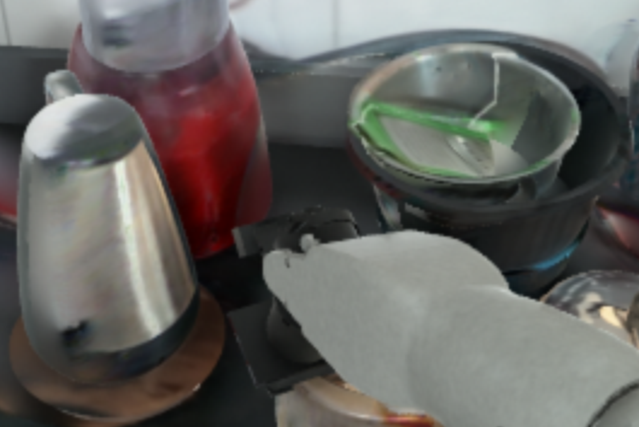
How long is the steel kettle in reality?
0.9 ft
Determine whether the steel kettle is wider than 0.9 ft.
No
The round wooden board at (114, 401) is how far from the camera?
4.5 ft
